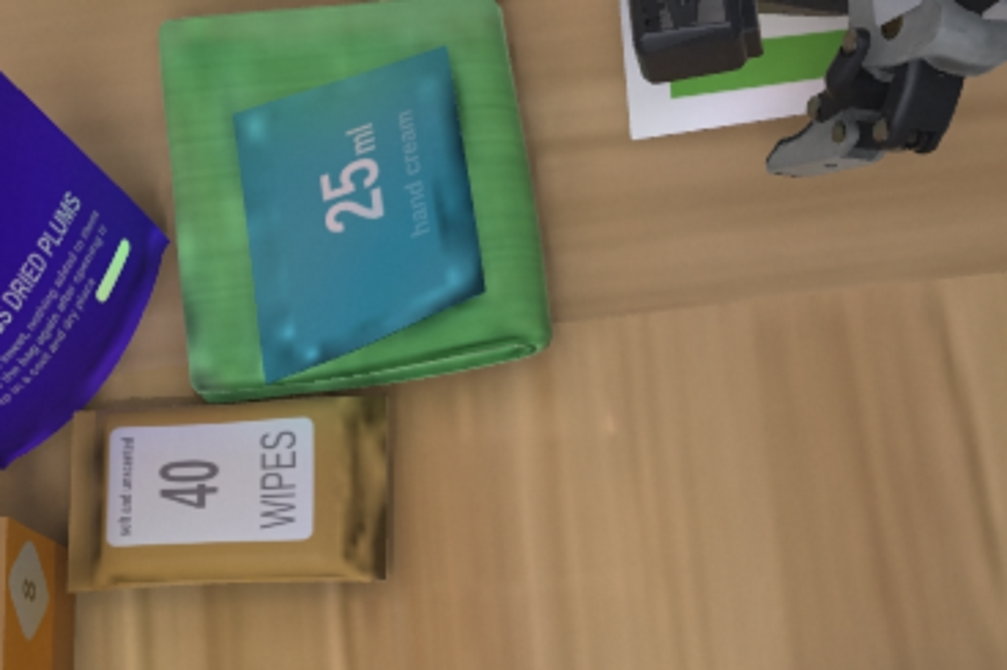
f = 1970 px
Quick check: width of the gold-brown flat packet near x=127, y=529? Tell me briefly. About 72 millimetres across.
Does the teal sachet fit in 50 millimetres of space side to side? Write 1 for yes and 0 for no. 0
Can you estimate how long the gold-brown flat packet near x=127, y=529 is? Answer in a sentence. I'd put the gold-brown flat packet near x=127, y=529 at 130 millimetres.
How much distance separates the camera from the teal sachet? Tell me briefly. Roughly 809 millimetres.
